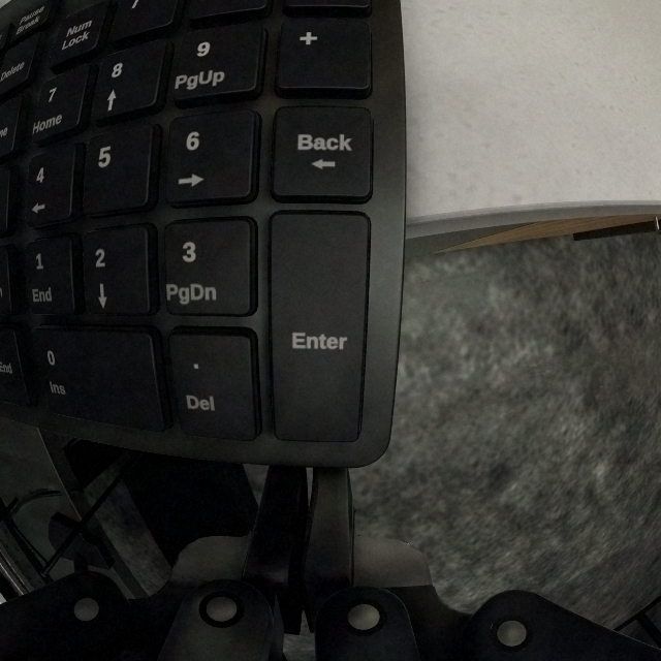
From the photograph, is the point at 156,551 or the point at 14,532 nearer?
the point at 14,532

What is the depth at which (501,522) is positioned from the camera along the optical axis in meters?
1.043

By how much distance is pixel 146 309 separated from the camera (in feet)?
0.174

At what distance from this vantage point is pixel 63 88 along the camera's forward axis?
42 mm

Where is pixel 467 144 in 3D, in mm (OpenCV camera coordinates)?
(30, -41, 62)

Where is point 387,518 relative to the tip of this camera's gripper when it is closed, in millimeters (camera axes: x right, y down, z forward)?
(203, 613, 953)

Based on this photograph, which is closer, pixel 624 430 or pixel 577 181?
pixel 577 181

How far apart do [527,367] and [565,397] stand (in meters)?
0.226

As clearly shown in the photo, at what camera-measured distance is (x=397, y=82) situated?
47mm

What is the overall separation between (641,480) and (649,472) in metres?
0.060

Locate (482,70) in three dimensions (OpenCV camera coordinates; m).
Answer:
(0.037, -0.063, 0.059)

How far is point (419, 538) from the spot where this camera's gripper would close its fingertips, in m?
1.254

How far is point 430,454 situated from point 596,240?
3.117 ft

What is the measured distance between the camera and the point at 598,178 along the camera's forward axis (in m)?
0.062

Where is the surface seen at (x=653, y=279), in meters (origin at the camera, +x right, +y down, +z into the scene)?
(1.315, -0.208, 0.919)

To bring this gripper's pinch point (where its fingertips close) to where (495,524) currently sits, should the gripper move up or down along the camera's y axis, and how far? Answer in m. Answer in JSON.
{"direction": "down", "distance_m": 0.707}

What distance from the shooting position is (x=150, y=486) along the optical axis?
2.675 ft

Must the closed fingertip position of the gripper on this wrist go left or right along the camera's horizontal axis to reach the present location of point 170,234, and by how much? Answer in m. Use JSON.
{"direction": "left", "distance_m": 0.021}

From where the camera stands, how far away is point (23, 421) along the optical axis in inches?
2.46

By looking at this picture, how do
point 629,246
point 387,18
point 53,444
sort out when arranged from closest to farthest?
point 387,18, point 53,444, point 629,246

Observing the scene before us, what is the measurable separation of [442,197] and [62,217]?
0.077m

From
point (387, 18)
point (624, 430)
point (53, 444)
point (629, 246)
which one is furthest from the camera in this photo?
point (624, 430)

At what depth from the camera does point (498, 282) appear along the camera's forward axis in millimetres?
925

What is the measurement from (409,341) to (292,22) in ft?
3.083

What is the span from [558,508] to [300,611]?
1.540 m

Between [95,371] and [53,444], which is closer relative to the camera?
[95,371]

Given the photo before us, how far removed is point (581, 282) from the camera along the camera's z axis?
924mm
